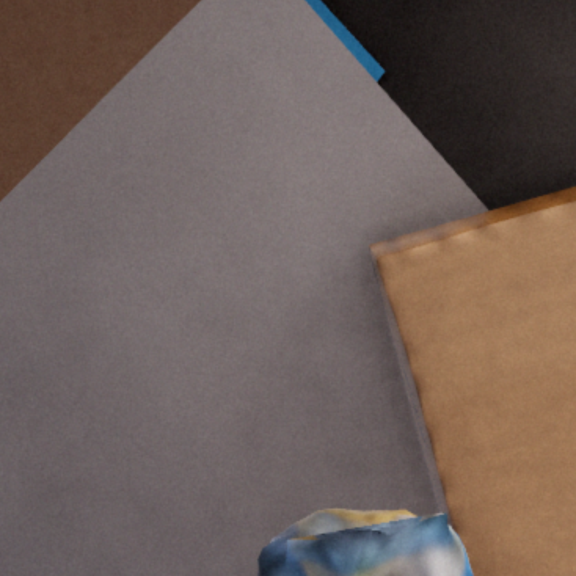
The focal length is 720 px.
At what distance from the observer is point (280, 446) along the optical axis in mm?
309

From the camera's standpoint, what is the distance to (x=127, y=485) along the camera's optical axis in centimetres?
31.8

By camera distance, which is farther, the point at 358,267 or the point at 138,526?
the point at 138,526

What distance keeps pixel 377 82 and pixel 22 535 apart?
0.248m

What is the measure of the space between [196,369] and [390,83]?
14.1 centimetres

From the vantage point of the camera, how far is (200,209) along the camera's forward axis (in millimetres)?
302

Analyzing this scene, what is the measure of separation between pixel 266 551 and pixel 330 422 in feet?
0.603

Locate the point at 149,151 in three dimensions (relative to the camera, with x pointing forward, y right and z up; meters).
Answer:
(0.302, -0.054, 0.054)

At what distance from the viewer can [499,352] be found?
6.66 inches

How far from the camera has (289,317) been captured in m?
0.303

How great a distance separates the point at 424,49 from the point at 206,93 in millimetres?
87

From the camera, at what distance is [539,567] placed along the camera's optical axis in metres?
0.174

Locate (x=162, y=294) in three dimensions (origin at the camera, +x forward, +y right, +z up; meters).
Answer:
(0.307, -0.052, -0.003)

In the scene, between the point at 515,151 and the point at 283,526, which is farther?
the point at 283,526

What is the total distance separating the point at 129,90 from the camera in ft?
0.986

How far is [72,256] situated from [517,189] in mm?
184

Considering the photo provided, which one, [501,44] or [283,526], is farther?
[283,526]

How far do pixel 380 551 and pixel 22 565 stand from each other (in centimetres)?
26.5

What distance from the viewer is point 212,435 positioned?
12.26 inches

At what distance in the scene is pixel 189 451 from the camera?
1.027ft

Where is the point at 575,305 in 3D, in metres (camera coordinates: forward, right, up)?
(0.166, 0.069, -0.004)
